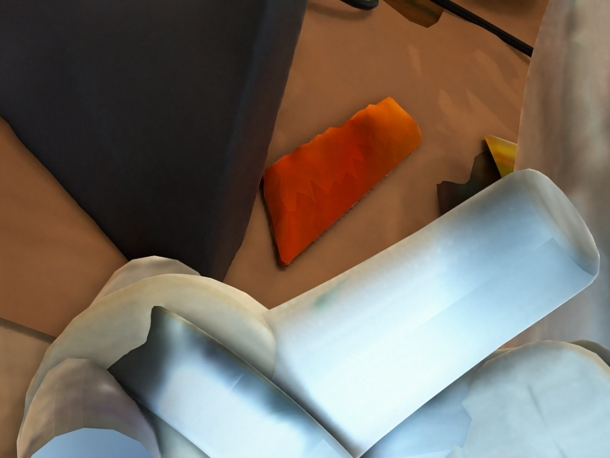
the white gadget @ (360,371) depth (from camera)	17 in.
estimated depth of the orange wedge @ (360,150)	25 in.
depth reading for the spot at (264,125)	23 in.
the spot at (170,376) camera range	17 in.
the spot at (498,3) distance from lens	29 in.
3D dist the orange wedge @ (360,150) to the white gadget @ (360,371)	8 in.
